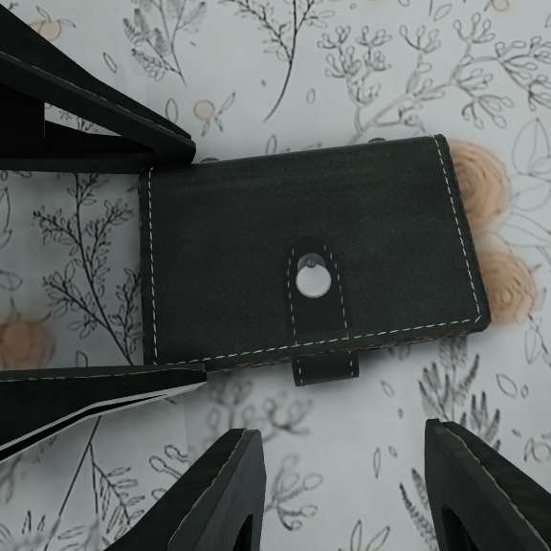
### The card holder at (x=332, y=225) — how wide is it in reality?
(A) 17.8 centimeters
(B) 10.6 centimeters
B

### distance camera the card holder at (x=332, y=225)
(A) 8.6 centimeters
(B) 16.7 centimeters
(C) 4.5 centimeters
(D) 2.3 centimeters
B

